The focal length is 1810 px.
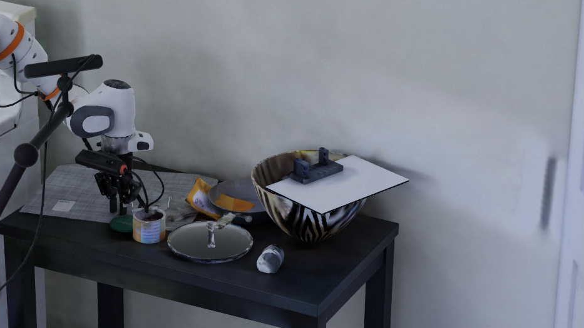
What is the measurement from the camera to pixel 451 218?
4551 mm

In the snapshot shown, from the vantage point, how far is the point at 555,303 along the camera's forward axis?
4496 millimetres

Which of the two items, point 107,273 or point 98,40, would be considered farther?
point 98,40

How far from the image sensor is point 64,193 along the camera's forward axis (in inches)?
186.68

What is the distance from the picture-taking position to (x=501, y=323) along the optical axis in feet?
15.066

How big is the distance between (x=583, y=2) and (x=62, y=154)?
64.38 inches

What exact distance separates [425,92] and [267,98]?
0.454 m

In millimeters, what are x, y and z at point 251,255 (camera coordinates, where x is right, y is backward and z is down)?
(-100, -4443, 225)

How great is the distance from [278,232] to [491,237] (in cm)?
53.5

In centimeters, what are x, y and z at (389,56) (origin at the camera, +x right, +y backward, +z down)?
(23.9, -446.9, -26.6)

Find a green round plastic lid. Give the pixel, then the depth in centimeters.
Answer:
[121,225], 455.9 centimeters

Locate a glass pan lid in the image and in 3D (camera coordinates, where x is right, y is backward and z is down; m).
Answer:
[197,238], at (-0.233, -4.462, 0.185)

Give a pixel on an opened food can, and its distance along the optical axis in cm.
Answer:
(141,229), 447.8 cm

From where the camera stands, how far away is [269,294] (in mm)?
4270

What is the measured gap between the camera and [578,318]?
4.315 metres

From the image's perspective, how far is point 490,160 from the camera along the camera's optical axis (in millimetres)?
4439

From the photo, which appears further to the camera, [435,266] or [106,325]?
[106,325]

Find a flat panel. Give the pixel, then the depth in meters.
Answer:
[352,175], 4.486 meters

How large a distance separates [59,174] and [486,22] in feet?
4.153

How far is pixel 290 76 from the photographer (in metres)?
4.627

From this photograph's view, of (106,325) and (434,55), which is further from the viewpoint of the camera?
(106,325)
